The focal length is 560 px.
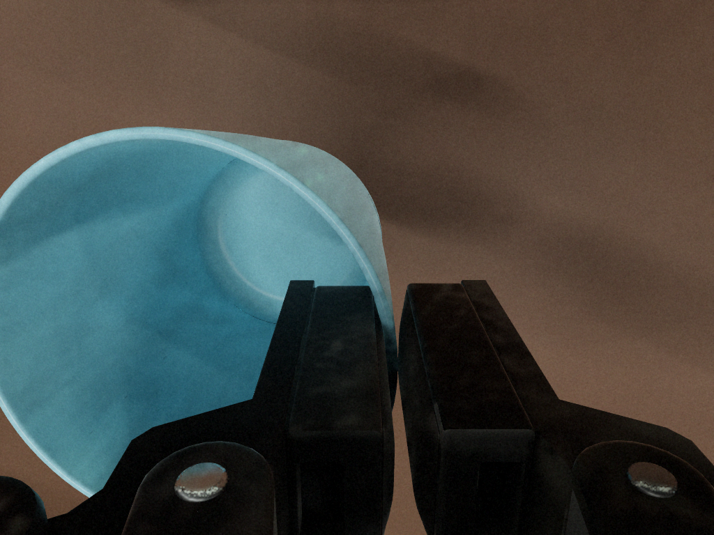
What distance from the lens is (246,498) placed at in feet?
0.153

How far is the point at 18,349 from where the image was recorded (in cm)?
10.8

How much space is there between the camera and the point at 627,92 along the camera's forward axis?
0.256 metres

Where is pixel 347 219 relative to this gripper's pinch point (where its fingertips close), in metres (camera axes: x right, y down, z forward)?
(-0.008, -0.020, -0.017)

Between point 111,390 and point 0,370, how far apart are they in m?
0.026

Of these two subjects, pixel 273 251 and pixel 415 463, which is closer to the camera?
pixel 415 463

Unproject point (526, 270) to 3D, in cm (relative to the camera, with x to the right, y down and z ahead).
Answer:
(8.8, 0.2, 28.7)

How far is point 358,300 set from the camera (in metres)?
0.096

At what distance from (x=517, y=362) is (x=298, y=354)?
1.19 inches

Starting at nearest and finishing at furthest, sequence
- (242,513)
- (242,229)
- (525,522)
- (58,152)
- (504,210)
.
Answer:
(242,513) → (525,522) → (58,152) → (242,229) → (504,210)

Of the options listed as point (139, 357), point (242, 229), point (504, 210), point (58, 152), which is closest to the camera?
point (58, 152)

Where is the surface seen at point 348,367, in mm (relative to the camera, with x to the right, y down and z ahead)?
(-1, 13, 74)

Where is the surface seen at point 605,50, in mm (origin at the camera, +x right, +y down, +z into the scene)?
(112, -98, 251)

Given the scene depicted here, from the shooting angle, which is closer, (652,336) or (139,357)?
(139,357)

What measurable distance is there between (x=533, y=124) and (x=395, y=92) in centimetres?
6.8

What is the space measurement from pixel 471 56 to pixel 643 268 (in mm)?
136

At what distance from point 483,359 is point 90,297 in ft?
0.305

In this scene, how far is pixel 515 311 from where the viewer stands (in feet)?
0.968

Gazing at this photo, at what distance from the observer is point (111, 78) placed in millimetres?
281

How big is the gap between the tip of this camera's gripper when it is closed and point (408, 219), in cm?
18.5

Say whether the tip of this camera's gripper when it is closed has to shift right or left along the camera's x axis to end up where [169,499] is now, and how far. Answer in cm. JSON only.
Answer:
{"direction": "left", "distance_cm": 2.2}

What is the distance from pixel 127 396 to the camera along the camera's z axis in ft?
0.420

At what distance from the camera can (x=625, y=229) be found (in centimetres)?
27.5

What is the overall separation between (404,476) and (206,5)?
0.921ft

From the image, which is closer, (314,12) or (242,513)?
(242,513)

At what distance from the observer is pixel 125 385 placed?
0.424 feet

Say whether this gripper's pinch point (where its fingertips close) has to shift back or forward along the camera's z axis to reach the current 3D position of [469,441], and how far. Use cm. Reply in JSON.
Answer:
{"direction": "back", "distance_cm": 4.5}
